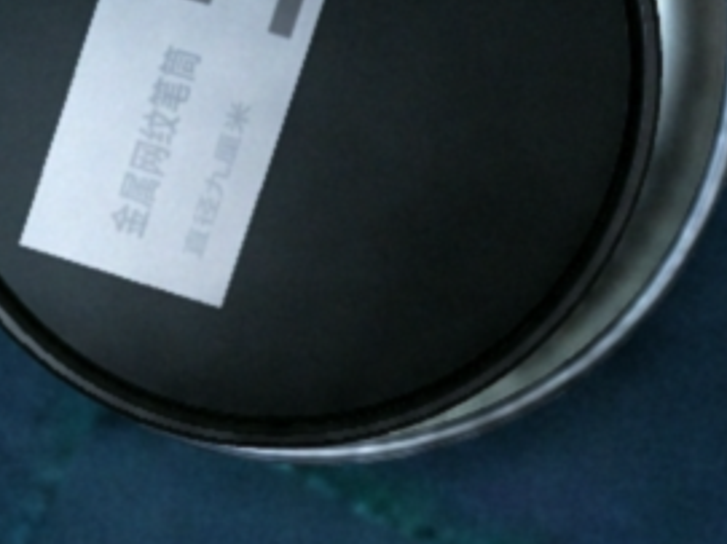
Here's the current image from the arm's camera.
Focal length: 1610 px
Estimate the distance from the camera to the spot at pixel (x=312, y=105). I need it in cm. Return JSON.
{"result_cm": 17.6}

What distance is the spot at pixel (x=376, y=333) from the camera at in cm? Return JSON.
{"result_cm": 17.9}

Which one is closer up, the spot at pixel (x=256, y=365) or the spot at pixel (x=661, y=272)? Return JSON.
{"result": "spot at pixel (x=256, y=365)"}

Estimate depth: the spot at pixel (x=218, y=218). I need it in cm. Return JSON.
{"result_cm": 17.7}

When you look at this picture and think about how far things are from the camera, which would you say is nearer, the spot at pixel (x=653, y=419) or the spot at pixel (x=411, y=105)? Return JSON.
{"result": "spot at pixel (x=411, y=105)"}

